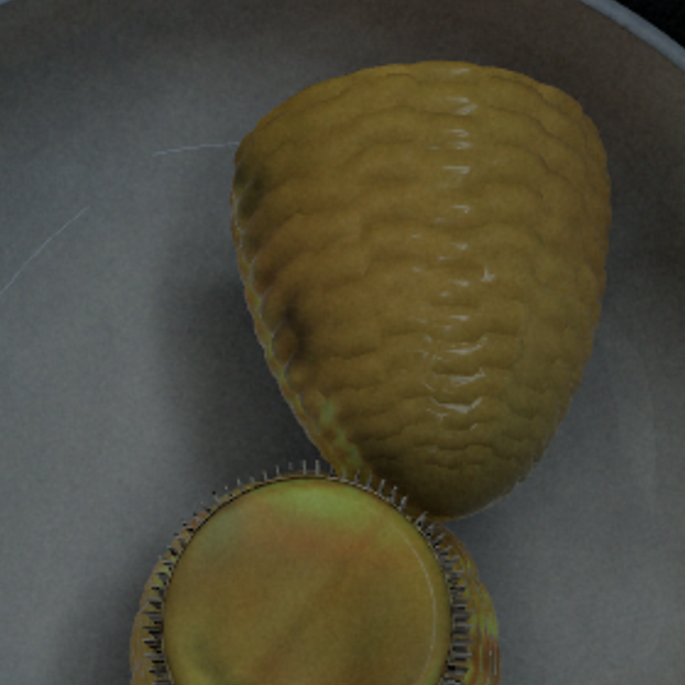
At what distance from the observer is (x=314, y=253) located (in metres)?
0.142

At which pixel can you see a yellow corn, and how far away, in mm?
(368,629), 130 mm

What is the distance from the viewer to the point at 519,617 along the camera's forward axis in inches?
6.67

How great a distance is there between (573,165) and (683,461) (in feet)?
0.137

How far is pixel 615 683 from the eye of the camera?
0.165 metres

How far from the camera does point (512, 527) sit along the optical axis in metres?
0.172

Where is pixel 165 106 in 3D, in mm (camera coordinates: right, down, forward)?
(-21, -27, 178)

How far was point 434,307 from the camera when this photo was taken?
0.138m

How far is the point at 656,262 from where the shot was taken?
172 millimetres

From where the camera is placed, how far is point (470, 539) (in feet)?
0.564

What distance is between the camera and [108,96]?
17.6 cm

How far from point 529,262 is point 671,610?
0.048 m

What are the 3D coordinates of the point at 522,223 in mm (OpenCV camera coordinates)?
(17, -11, 141)

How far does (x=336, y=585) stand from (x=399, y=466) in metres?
0.014
